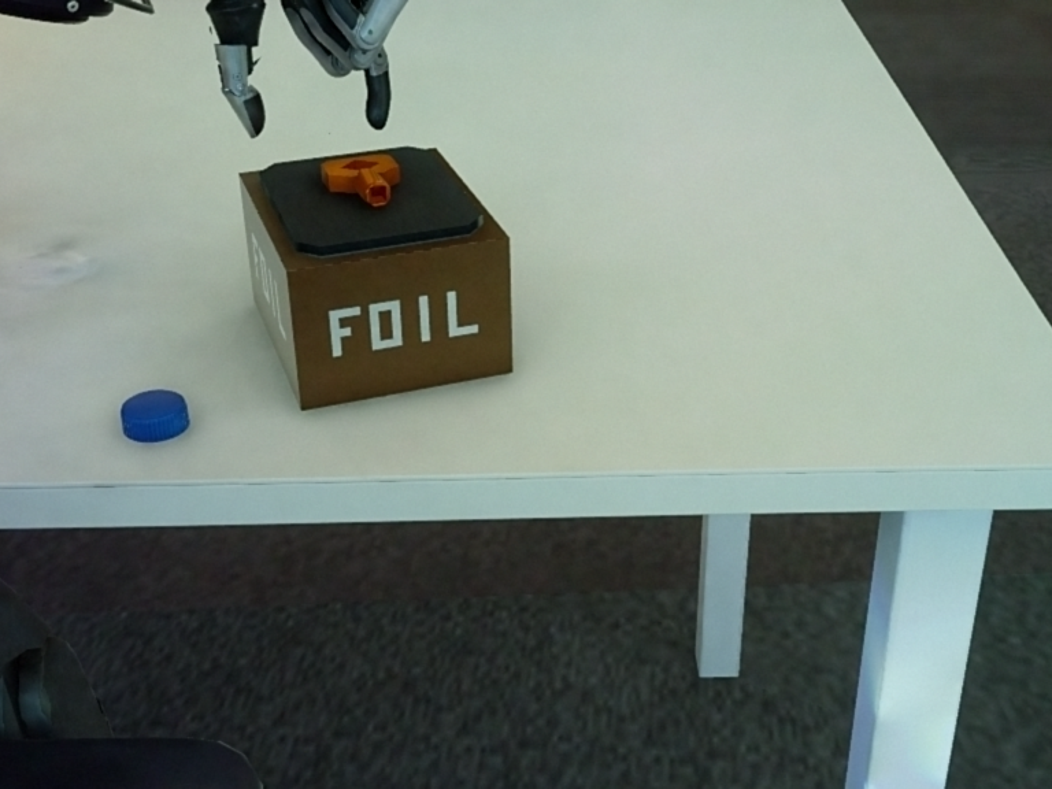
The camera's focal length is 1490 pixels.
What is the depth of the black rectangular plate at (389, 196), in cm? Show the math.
Real size ≈ 9.3 cm
Endpoints: (275, 213), (460, 187)
Size in pixels = √((460 - 275)² + (213 - 187)²) = 187 px
Depth = focal length · real size / size in pixels = 1490 · 9.3 / 187 = 74.1 cm
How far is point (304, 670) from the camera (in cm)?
168.7
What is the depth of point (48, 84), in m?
1.14
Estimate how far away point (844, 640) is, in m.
1.74
